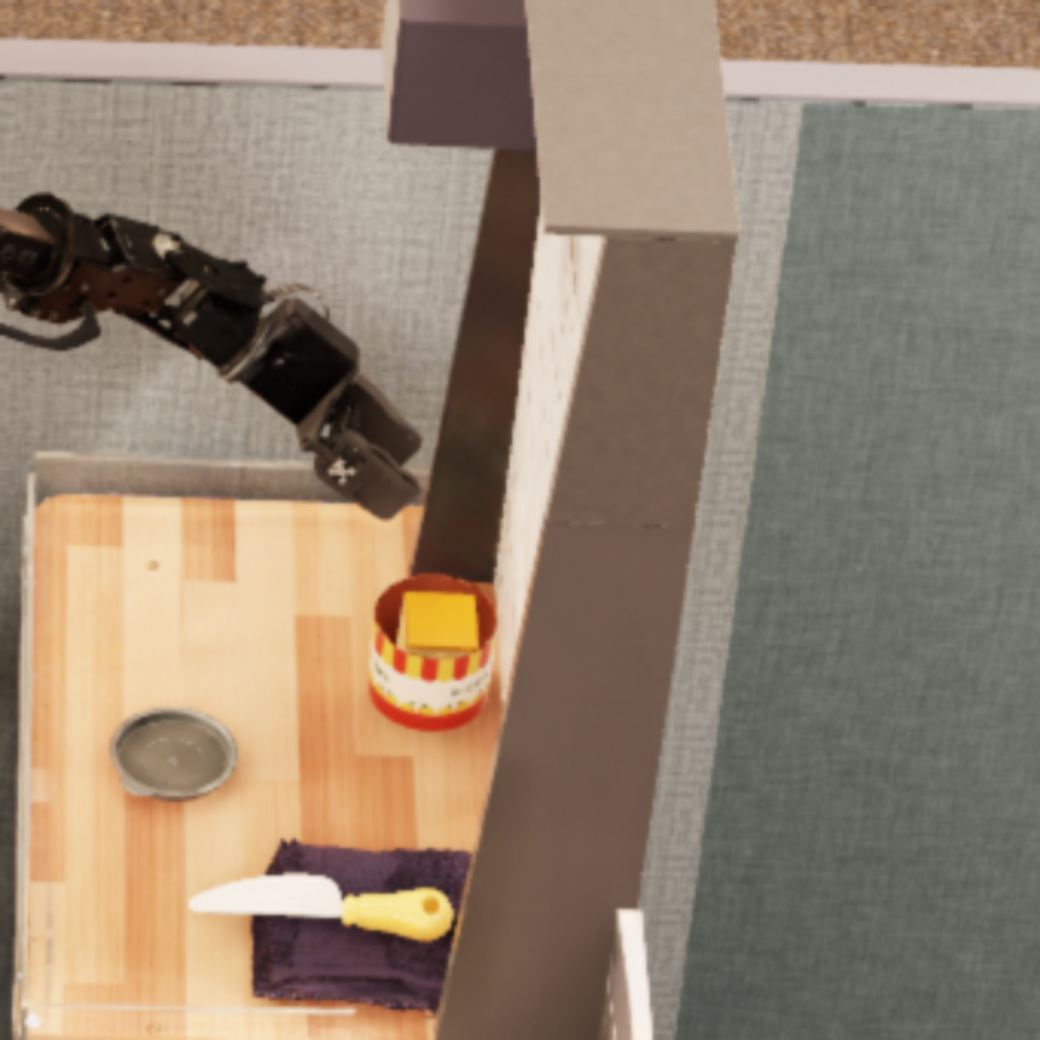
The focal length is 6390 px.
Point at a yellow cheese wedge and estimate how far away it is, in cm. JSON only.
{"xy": [431, 614], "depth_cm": 328.8}
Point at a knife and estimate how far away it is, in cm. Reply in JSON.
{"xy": [279, 901], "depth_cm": 317.9}
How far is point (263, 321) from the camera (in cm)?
320.0
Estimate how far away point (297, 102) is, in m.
3.308
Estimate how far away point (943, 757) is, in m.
3.653
